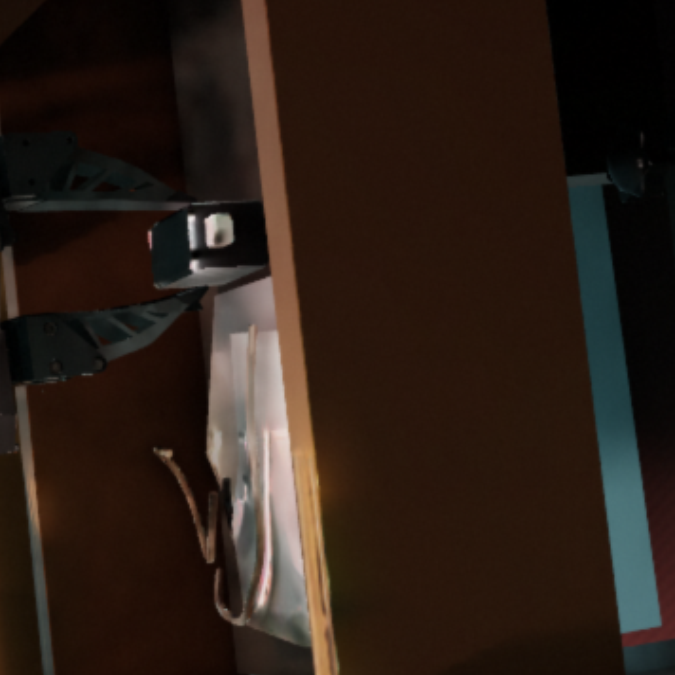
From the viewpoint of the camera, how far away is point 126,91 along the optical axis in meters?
0.895

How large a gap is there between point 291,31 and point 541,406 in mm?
130

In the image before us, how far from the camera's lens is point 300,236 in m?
0.551

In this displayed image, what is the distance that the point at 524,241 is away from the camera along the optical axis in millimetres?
577

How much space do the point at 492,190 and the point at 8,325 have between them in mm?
268

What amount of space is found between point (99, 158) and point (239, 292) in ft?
0.261

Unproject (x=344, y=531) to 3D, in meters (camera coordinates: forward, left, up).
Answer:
(0.545, -0.002, -0.054)

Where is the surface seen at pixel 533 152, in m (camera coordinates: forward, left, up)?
(0.582, -0.058, 0.055)

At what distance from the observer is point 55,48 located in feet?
2.902

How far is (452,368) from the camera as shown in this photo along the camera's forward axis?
22.19 inches

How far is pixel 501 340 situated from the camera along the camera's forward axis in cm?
57.1

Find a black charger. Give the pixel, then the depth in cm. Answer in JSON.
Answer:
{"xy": [224, 258], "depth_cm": 79.5}

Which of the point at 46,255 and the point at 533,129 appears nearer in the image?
the point at 533,129

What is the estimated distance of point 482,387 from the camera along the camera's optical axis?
1.859ft

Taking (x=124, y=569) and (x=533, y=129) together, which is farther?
(x=124, y=569)

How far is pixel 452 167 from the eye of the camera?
0.571 meters

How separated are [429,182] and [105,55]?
1.183 ft
